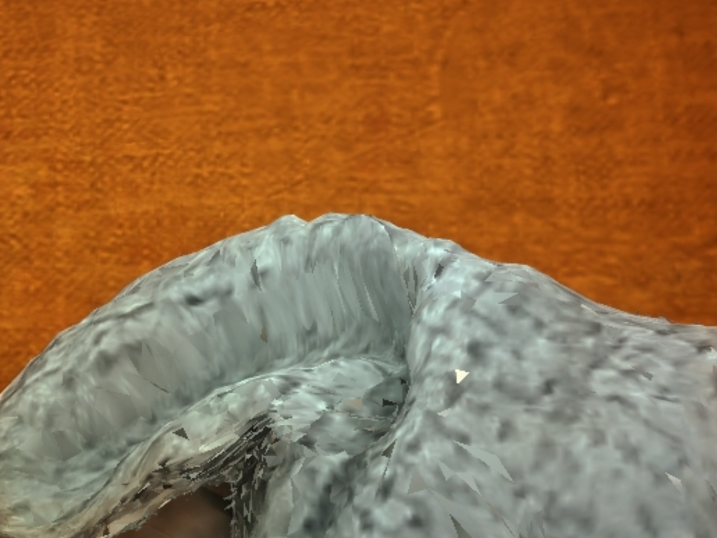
Prompt: Of point column 387, row 230 and point column 229, row 103, which has the smaller depth?
Response: point column 387, row 230

Prompt: Find the distance between point column 32, row 234 and the camera. Roughly is fine.
Response: 0.68 metres

Prompt: When you look at this picture and think about how far things are from the camera, which would you say is nearer, point column 447, row 531 or point column 582, row 127?
Response: point column 447, row 531

Prompt: the depth at point column 582, row 404? Roughly is fine.
Response: 0.55 metres

Prompt: Tell me the distance from the camera to point column 306, row 262. Roughly is fine.
Response: 0.59 metres

